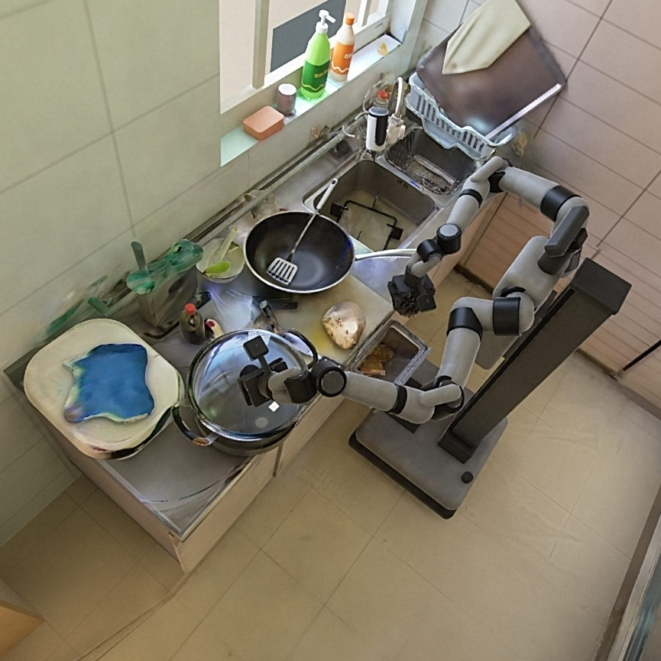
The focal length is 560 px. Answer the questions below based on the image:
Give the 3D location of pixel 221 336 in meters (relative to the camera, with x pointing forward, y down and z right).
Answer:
(1.415, 0.014, -0.273)

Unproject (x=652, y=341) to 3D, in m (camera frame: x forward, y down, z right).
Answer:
(2.348, 0.045, 1.368)

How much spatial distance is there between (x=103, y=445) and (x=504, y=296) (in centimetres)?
99.4

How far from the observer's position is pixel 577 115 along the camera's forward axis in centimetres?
193.6

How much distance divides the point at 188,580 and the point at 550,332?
1465mm

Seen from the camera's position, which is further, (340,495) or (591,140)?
(340,495)

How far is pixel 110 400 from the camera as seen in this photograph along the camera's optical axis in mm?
1277

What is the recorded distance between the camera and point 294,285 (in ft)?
5.59

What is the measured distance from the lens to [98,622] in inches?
74.15

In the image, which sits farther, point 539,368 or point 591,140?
point 591,140

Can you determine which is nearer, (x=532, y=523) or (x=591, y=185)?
(x=591, y=185)

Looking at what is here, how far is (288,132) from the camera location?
1785mm

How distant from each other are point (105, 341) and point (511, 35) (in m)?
1.61

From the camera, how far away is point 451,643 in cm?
200.2

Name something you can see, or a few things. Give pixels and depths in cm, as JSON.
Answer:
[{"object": "dark rectangular tray", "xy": [527, 56], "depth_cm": 188.7}, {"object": "plastic dish basket", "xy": [453, 137], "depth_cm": 215.9}, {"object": "blue cloth", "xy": [111, 389], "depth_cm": 129.1}, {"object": "utensil holder", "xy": [162, 298], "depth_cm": 149.0}, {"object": "cream dish cloth", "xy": [504, 23], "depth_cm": 183.8}, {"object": "cream rounded-square slab", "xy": [45, 371], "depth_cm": 130.7}]

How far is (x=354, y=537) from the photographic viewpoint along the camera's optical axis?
2.14 m

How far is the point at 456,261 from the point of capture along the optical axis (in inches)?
104.48

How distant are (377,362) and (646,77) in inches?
49.00
